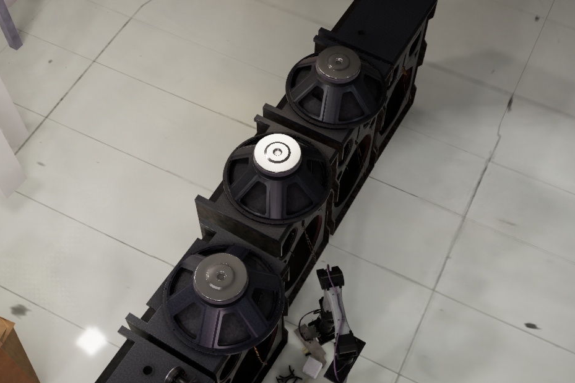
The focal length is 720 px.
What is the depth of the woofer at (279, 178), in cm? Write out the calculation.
Physical size ~ 45.8 cm
Opposite edges: (222, 178), (332, 178)
Size in pixels = 332 - 222 = 110 px
Distance = focal length * physical size / size in pixels = 720 * 45.8 / 110 = 299.8 cm
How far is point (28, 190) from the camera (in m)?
3.98
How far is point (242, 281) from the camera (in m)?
2.59
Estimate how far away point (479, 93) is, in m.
4.42
